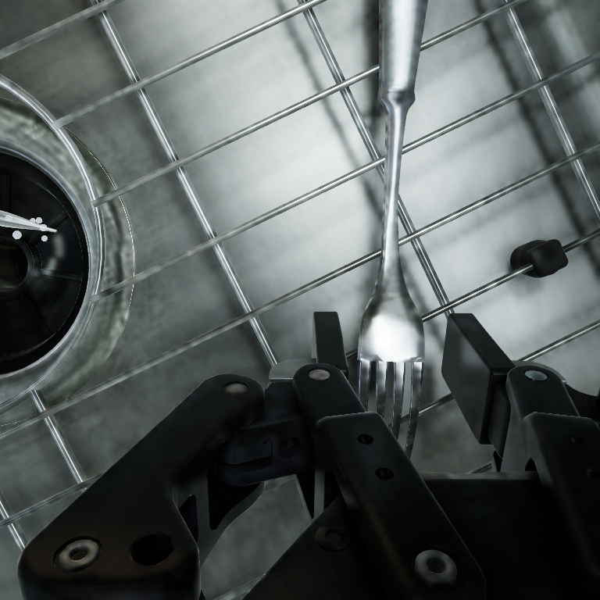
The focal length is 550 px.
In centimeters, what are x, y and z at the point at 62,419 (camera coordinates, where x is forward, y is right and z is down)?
(20.7, -8.9, 4.5)

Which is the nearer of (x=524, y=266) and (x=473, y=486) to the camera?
(x=473, y=486)

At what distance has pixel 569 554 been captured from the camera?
0.076m

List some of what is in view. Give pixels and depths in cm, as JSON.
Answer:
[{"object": "steel fork", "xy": [387, 331], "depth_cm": 16.7}, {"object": "sink grid", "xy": [341, 80], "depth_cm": 17.7}]

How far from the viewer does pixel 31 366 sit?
20.7cm

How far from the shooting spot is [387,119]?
173 mm

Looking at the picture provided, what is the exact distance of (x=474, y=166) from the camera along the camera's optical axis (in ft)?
0.640

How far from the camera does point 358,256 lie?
200mm

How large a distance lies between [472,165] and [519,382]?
0.100 metres

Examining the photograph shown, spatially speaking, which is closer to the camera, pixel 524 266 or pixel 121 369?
pixel 524 266

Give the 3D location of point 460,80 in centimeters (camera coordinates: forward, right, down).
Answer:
(19.3, 5.6, -7.7)

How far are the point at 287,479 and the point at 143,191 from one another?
0.377 feet

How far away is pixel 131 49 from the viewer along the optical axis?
198 mm

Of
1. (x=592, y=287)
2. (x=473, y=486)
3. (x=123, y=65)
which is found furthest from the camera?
(x=592, y=287)

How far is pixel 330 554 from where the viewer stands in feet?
0.258

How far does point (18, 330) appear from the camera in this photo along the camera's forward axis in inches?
8.98

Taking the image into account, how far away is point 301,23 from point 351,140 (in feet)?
0.144

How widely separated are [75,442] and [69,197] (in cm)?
9.1
